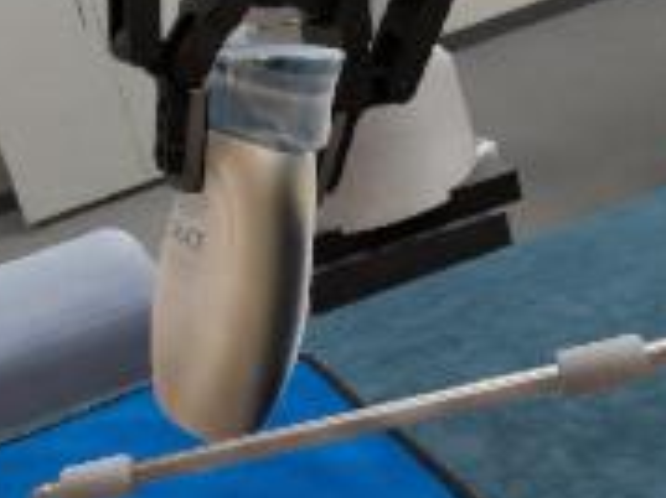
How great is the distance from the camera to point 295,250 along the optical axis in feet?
1.346

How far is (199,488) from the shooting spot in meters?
0.537

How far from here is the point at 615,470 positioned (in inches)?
19.10

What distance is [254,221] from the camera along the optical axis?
0.407 meters

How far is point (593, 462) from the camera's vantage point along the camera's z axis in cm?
49.4

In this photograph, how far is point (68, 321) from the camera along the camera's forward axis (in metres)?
0.792

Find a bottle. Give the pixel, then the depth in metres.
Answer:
[206, 340], 0.415 metres

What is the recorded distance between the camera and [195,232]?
0.423 meters

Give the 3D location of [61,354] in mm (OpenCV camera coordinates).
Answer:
(-189, 73, 785)

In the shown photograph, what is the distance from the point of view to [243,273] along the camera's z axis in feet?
1.335

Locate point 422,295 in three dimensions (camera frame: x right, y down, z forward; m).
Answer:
(0.050, 0.028, 0.696)
